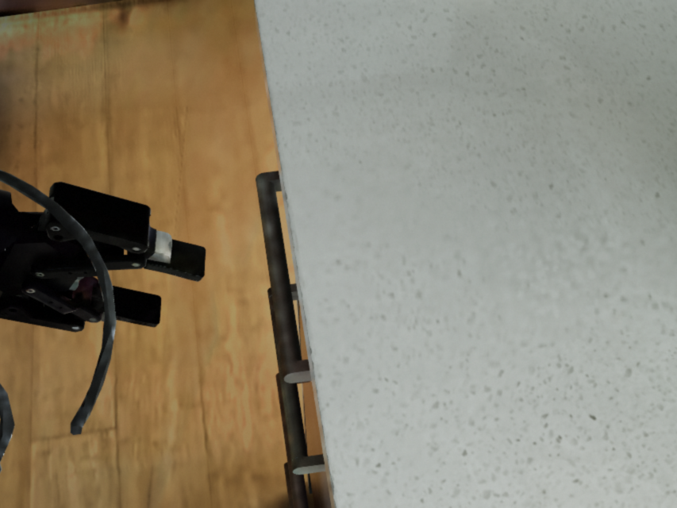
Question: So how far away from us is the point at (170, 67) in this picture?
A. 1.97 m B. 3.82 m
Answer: A

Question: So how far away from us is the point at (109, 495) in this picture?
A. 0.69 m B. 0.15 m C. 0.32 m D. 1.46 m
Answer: D

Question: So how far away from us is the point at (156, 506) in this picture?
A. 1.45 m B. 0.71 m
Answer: A

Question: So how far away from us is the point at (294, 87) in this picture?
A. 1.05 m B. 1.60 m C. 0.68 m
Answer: C

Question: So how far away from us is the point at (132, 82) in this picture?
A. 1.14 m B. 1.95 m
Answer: B

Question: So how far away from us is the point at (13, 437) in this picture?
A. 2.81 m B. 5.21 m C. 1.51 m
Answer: C

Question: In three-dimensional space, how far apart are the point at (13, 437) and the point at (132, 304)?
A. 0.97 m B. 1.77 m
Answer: A

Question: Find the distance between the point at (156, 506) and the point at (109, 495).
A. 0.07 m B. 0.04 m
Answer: A

